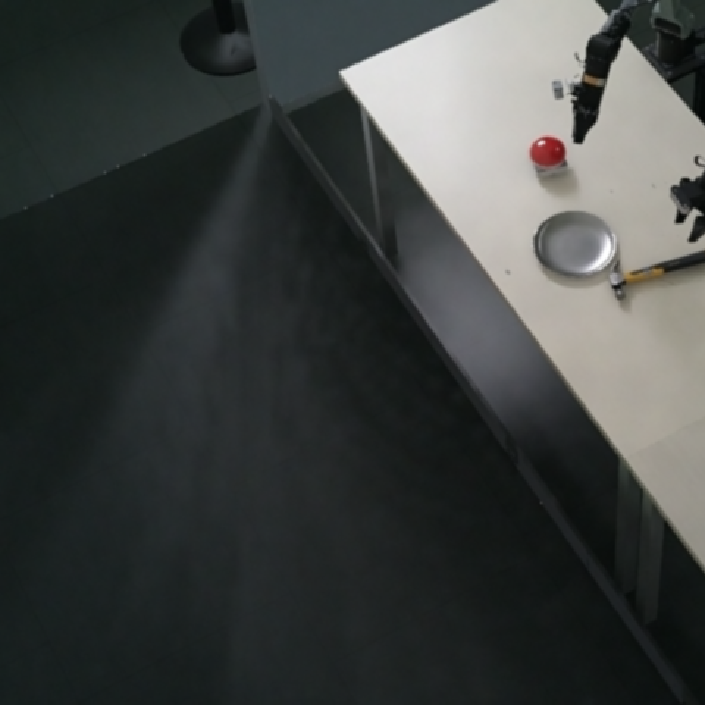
### I'm wondering whether the silver metal plate at (x=554, y=244) is less wide than 0.41ft. (Y/N)
N

### check: width of the red button < 0.44ft? (Y/N)
Y

